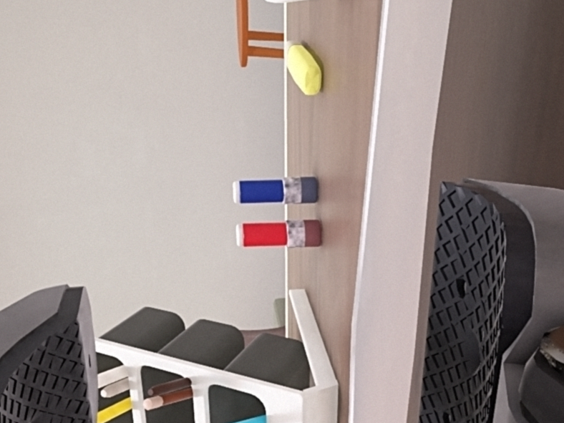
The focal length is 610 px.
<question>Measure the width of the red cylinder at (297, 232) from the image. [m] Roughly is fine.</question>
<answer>0.03 m.</answer>
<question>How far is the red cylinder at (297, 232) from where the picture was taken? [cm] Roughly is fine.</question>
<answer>47 cm.</answer>
